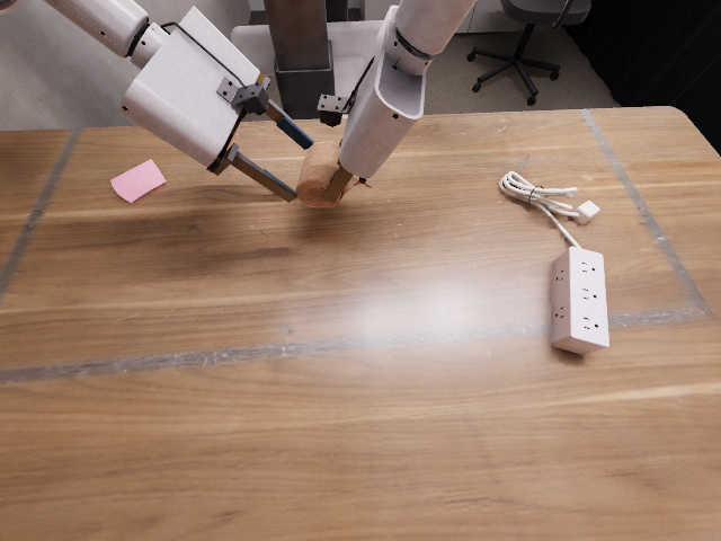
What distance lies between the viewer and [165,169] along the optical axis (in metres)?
0.563

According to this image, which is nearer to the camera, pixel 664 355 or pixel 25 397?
pixel 25 397

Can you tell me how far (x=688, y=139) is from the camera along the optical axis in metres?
0.617

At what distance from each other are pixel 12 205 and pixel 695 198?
1.194 meters

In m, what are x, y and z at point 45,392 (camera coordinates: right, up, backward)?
(-0.400, -0.155, -0.387)

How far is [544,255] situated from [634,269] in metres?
0.137

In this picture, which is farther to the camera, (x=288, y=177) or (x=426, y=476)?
(x=288, y=177)

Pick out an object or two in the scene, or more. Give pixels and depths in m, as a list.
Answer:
- pink sticky note [122, 185]: 0.537 m
- white power strip [586, 317]: 0.392 m

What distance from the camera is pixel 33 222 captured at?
1.659 ft

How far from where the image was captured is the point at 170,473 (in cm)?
34.9

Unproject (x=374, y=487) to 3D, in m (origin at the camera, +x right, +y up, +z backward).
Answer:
(0.016, -0.246, -0.346)

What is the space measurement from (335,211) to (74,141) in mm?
539

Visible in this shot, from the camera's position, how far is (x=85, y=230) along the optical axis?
0.500 metres

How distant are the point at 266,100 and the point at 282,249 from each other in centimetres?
21.3

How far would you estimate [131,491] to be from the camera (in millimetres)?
341

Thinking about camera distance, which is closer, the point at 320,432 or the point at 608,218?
the point at 320,432

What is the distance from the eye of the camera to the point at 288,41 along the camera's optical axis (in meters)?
0.661

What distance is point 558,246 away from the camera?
19.54 inches
